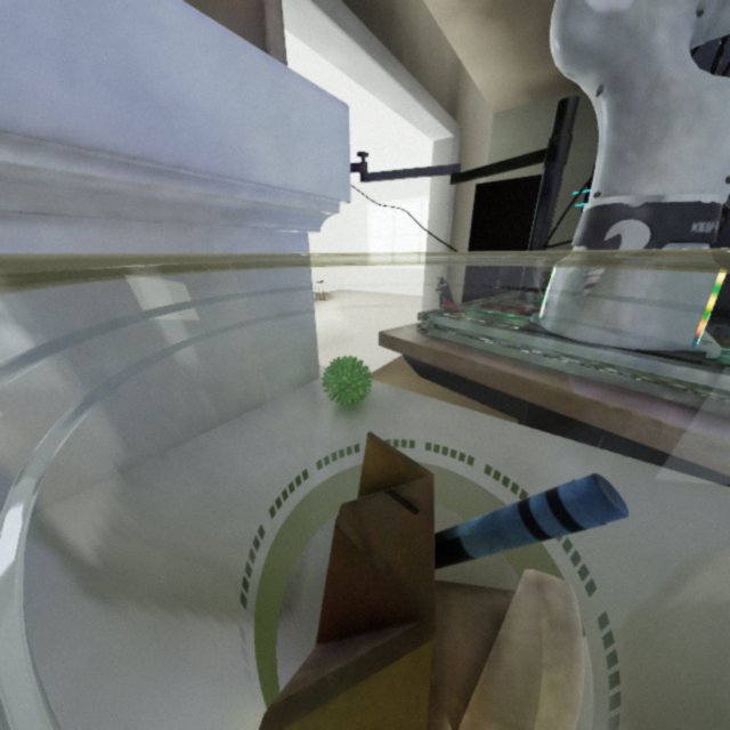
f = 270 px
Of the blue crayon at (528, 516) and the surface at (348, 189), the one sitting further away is the surface at (348, 189).
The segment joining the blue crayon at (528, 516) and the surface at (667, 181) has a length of 378 millimeters.
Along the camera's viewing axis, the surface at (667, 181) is 253 millimeters out.
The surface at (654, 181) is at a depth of 258 millimeters.
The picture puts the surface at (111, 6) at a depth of 98 millimeters.
